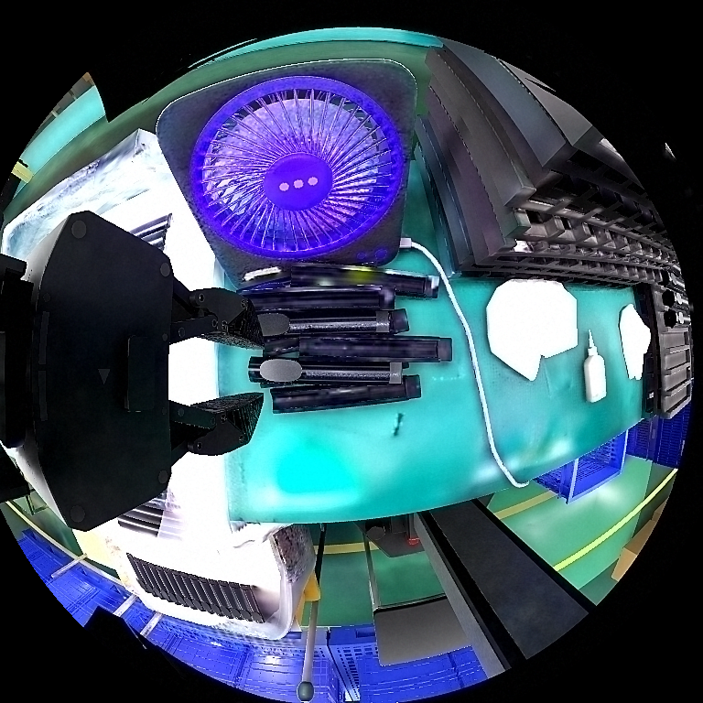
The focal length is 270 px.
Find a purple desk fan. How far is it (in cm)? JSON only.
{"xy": [304, 177], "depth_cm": 14.0}
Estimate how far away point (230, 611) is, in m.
0.321
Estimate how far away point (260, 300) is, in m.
0.217
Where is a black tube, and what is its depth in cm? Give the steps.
Location: (263, 367)
Edge pixels: (248, 368), (402, 375)
Size in pixels = sqrt((402 - 248)^2 + (375 - 368)^2) = 154 px
True size: about 13.0 cm
Distance = focal length * true size / size in pixels = 270 * 13.0 / 154 = 22.8 cm
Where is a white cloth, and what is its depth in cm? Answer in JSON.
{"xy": [513, 322], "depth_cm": 22.7}
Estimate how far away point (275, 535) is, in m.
0.320
